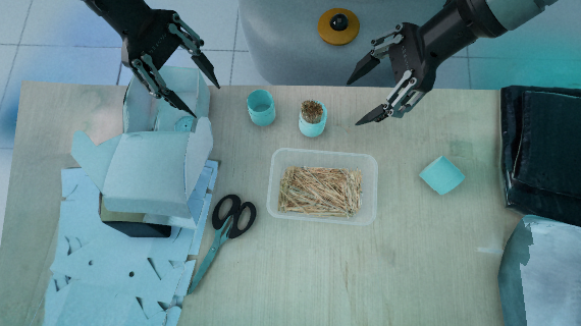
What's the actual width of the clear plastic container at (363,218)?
12.1 centimeters
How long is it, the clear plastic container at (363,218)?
17.9 centimeters
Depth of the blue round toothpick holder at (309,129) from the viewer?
48.5 centimeters
